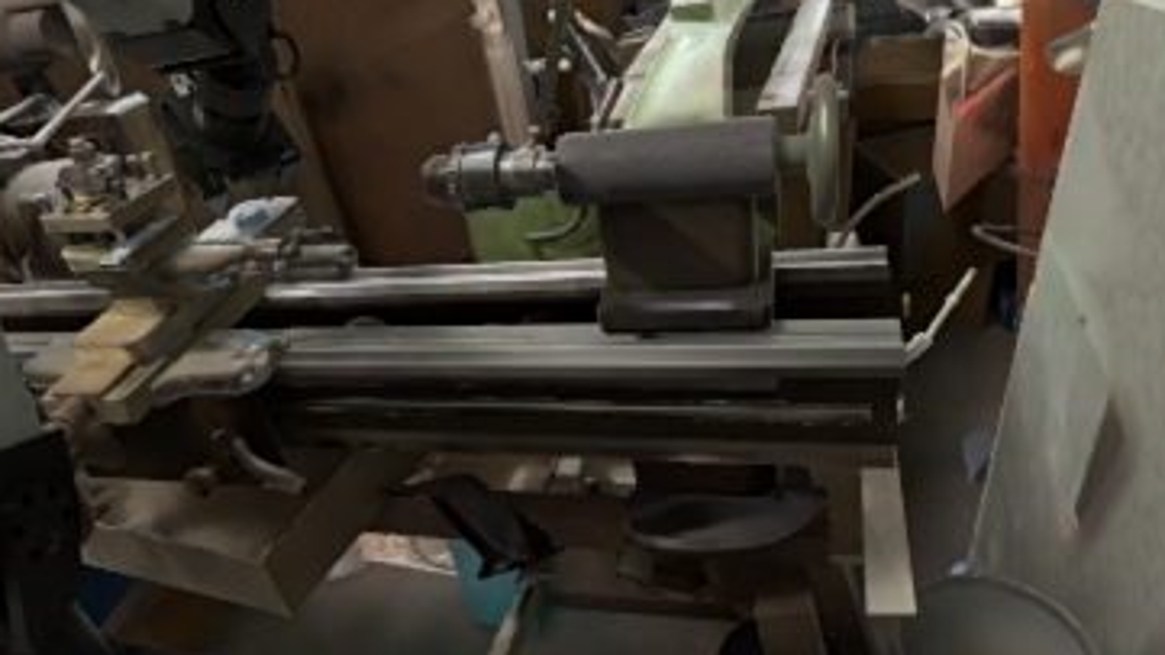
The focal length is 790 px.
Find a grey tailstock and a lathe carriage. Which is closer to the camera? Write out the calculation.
Grey tailstock: pixel (637, 191), depth ≈ 54.2 cm
Lathe carriage: pixel (124, 398), depth ≈ 60.6 cm
Depths: 54.2 < 60.6
Answer: grey tailstock
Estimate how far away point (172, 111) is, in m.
0.68
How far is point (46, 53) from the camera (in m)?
1.14
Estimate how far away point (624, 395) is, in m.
0.61
